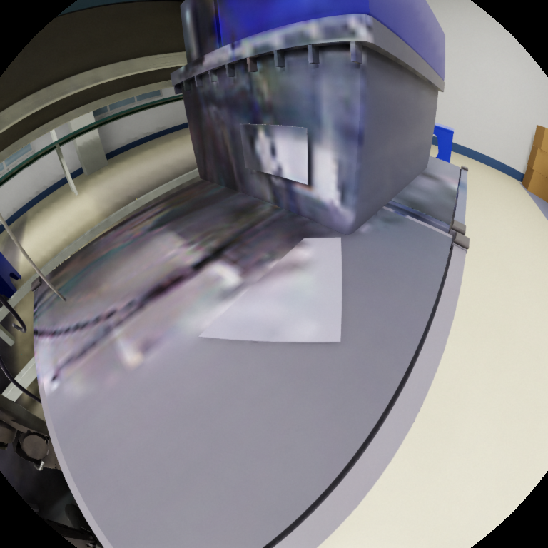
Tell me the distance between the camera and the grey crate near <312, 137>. 17.6 cm.
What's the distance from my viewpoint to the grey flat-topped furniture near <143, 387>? 12.0 cm.
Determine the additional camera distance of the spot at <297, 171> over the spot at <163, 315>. 3.7 cm.
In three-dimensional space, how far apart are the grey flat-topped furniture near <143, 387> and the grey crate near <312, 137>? 23.1 cm.
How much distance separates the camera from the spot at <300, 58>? 13.0 cm.
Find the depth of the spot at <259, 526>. 6.3 cm.
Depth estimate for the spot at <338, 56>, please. 11.1 cm.
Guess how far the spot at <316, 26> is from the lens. 9.5 cm.
